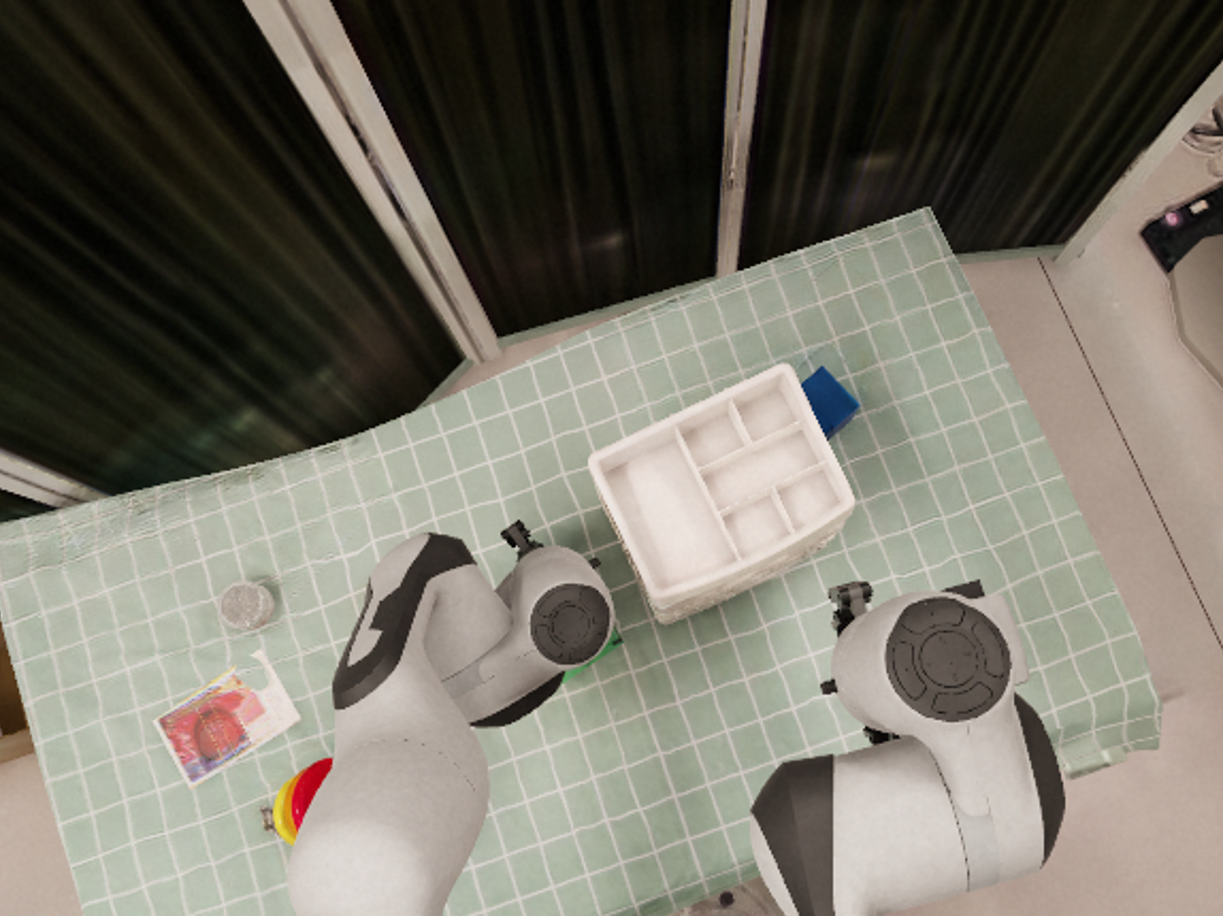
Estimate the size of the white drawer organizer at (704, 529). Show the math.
Real span ≈ 22.0 cm
Edge pixels: (621, 545), (828, 443)
Span in the image = √((828 - 621)² + (545 - 443)²) = 231 px
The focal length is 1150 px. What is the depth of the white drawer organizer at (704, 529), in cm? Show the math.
Depth = focal length · real span / span in the image = 1150 · 22.0 / 231 = 109.5 cm
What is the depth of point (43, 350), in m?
1.176
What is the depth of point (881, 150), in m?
1.662
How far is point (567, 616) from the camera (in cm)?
96.2
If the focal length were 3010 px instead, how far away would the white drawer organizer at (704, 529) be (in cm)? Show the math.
Depth = focal length · real span / span in the image = 3010 · 22.0 / 231 = 286.7 cm
